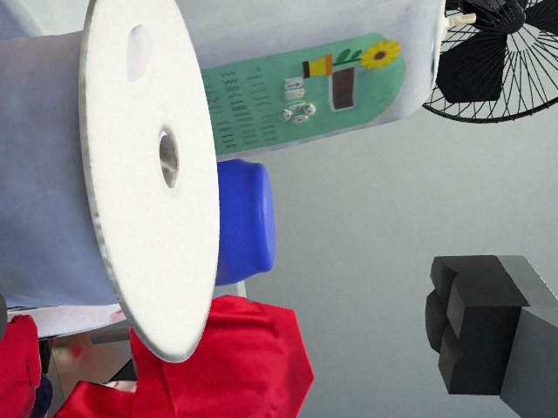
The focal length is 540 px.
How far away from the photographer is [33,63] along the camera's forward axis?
0.141m

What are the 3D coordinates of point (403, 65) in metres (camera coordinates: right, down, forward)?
(0.082, -0.094, 0.357)

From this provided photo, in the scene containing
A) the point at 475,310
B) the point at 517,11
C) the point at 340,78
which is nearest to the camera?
the point at 475,310

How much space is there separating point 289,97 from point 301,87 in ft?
0.035

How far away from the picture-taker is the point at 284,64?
0.332 meters

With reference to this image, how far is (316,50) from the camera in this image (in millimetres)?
324

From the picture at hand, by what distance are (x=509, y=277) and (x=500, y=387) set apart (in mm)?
18

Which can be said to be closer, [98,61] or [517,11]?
[98,61]

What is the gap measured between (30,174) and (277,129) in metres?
0.275

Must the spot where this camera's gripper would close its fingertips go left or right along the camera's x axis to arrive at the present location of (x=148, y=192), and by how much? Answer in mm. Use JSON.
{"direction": "left", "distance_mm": 24}

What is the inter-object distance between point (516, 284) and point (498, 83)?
1.020 metres

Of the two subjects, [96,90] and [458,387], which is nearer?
[458,387]

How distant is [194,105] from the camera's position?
0.204m

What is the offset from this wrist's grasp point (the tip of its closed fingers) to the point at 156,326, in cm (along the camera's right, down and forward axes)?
(-2.0, 1.6, 3.8)

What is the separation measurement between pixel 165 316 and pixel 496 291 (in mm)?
92

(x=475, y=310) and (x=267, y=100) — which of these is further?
(x=267, y=100)

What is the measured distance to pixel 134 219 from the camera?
13.5 cm

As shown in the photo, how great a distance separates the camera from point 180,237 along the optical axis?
17.3cm

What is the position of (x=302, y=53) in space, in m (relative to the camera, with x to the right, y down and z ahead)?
(0.014, -0.093, 0.325)

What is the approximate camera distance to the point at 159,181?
15.9 cm

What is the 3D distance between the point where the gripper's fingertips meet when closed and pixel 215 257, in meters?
0.115

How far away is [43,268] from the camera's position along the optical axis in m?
0.143

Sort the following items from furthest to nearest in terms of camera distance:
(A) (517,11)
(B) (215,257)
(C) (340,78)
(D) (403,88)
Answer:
(A) (517,11) > (D) (403,88) > (C) (340,78) > (B) (215,257)

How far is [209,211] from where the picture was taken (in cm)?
21.1

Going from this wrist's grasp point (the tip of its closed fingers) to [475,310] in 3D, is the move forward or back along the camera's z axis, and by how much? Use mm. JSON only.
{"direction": "back", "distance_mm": 20}

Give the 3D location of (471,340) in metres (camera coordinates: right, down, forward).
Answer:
(0.029, 0.020, 0.082)
